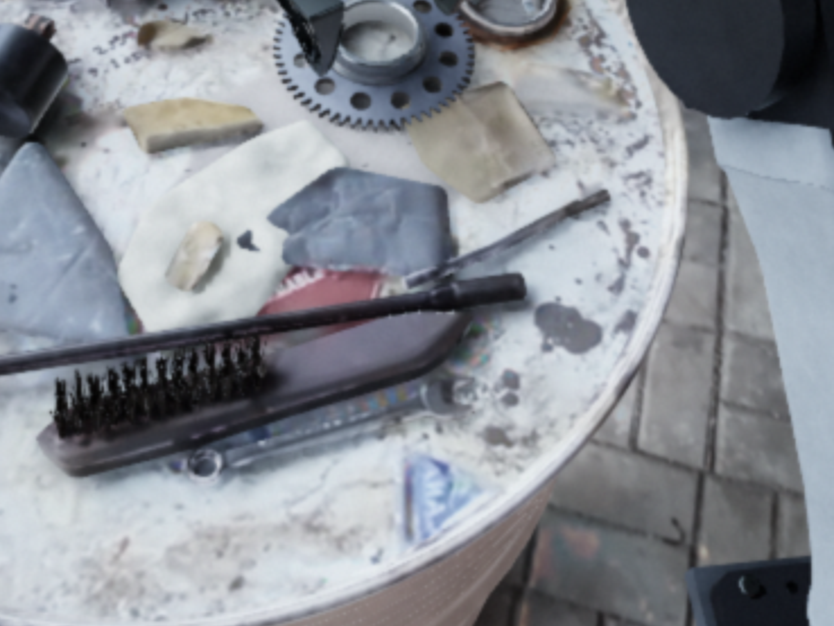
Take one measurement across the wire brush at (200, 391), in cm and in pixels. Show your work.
Actual span ≈ 20.9 cm
Endpoints: (36, 437), (474, 316)
Apparent span = √((474 - 36)² + (437 - 316)²) = 454 px
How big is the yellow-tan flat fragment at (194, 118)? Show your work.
Actual span ≈ 6.4 cm
Endpoints: (131, 131), (248, 108)
Apparent span = √((248 - 131)² + (131 - 108)²) = 119 px
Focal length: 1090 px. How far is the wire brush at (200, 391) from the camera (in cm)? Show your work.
Distance = focal length × actual span / apparent span = 1090 × 20.9 / 454 = 50.2 cm
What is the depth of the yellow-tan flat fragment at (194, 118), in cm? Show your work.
Distance = focal length × actual span / apparent span = 1090 × 6.4 / 119 = 58.6 cm
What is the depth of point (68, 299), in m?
0.53
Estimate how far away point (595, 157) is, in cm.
62.4
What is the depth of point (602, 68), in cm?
66.3
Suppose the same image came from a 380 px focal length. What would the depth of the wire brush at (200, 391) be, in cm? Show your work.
Distance = focal length × actual span / apparent span = 380 × 20.9 / 454 = 17.5 cm
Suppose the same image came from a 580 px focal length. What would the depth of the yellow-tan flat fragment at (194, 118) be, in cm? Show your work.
Distance = focal length × actual span / apparent span = 580 × 6.4 / 119 = 31.2 cm
